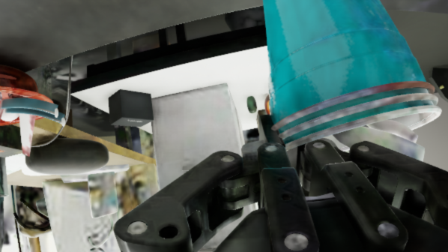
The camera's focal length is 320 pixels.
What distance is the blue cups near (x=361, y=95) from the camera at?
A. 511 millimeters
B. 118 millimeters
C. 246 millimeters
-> B. 118 millimeters
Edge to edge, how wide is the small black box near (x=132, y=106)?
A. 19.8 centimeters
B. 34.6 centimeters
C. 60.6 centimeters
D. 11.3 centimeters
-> D. 11.3 centimeters
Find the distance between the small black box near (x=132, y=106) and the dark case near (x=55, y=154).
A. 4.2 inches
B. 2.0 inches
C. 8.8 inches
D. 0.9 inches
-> C. 8.8 inches
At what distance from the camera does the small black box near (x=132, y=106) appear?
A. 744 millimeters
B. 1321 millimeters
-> A. 744 millimeters
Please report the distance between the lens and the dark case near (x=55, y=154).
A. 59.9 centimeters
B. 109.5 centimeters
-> A. 59.9 centimeters
